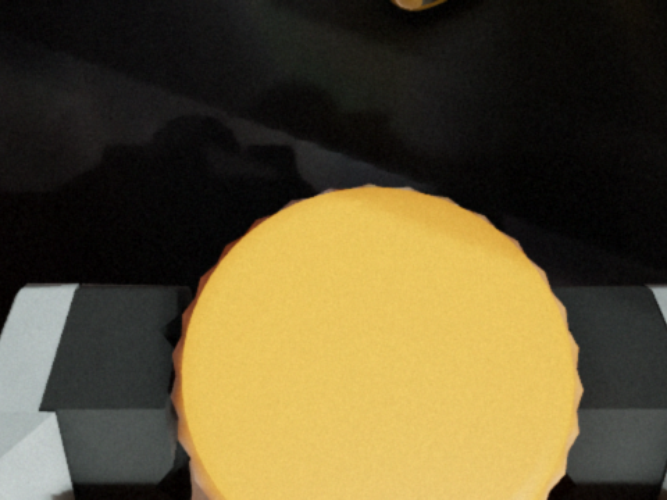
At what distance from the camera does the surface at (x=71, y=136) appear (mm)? 342 mm from the camera.
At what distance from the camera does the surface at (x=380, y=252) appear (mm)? 73 mm from the camera.
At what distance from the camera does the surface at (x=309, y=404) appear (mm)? 69 mm from the camera.
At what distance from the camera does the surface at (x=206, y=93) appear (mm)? 348 mm from the camera.
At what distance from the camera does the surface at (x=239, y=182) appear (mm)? 337 mm from the camera.
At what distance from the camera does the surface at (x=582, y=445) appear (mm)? 76 mm from the camera.
